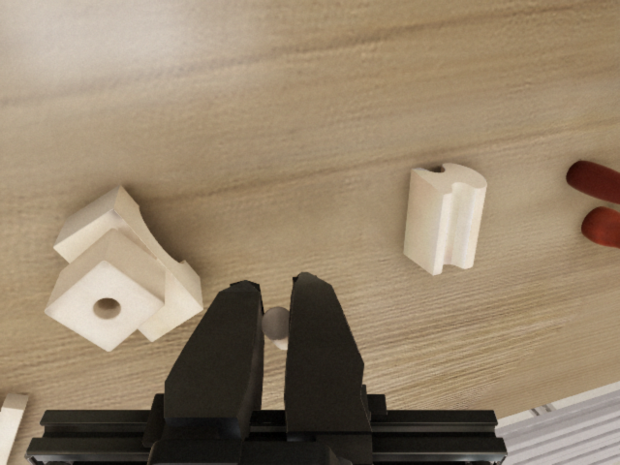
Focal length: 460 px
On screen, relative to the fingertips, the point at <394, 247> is higher.
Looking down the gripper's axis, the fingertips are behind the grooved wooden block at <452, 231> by 0.095 m.
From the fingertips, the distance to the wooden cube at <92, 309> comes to 0.079 m.
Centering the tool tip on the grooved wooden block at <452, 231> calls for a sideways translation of 0.085 m to the right.
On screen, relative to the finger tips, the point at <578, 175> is higher.
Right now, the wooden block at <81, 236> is 0.099 m from the gripper tips.
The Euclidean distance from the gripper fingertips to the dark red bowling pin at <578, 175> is 0.221 m.
